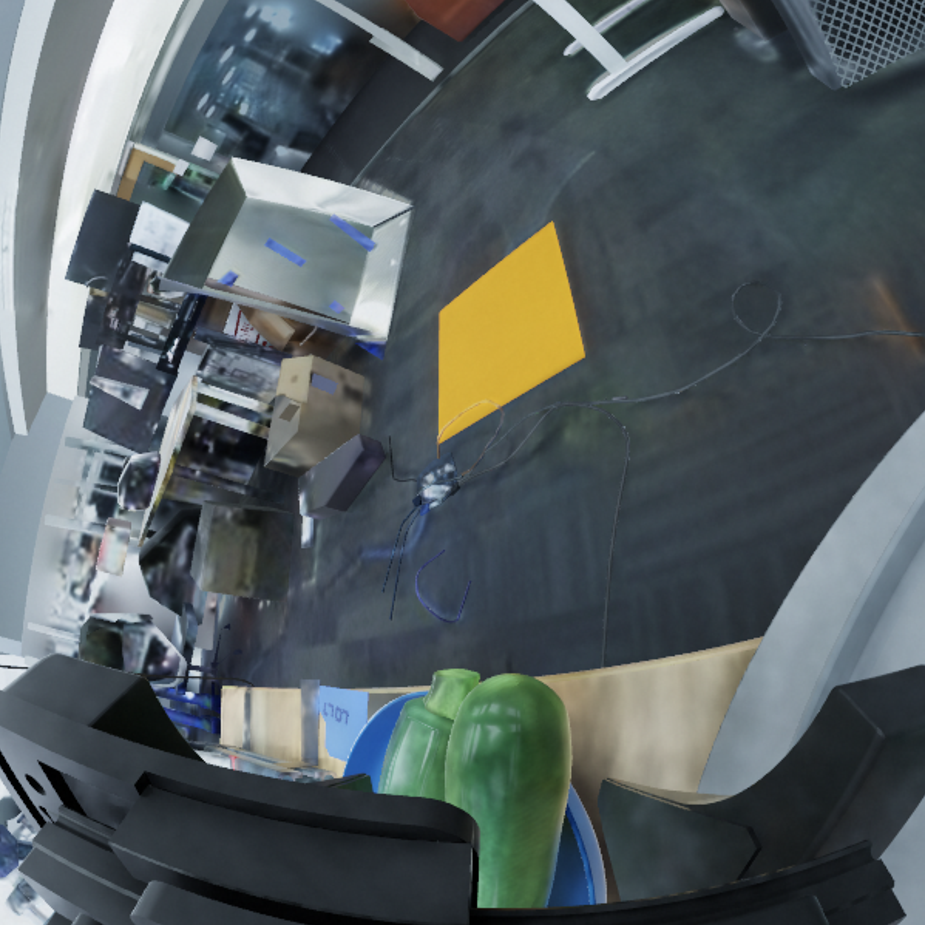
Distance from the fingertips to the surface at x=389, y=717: 12 cm.
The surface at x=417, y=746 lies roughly 5 cm from the fingertips.
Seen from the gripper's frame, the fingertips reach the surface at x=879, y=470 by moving 11 cm right, 10 cm up and 1 cm forward.
